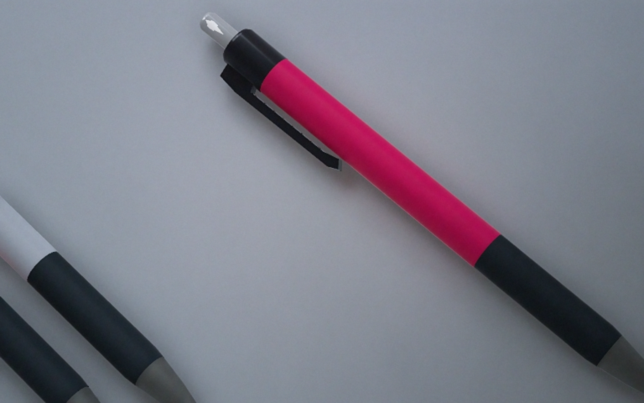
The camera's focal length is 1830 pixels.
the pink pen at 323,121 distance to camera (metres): 0.429
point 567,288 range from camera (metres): 0.418
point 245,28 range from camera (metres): 0.438
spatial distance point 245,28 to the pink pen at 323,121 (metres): 0.031
